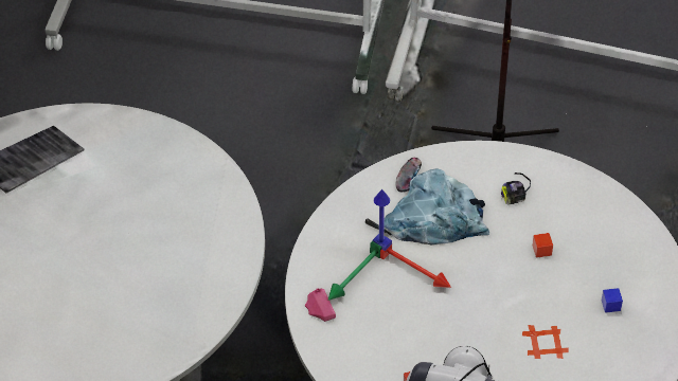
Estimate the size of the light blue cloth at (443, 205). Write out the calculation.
Real size ≈ 28.6 cm
Endpoints: (387, 214), (479, 200)
Apparent size = √((479 − 387)² + (214 − 200)²) = 93 px
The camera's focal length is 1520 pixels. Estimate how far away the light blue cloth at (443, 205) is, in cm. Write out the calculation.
Depth = focal length × real size / apparent size = 1520 × 28.6 / 93 = 467.4 cm
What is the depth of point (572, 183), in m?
4.739
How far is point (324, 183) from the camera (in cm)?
572.3
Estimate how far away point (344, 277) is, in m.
4.504
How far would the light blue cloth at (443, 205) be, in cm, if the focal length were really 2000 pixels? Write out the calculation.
Depth = focal length × real size / apparent size = 2000 × 28.6 / 93 = 615.1 cm
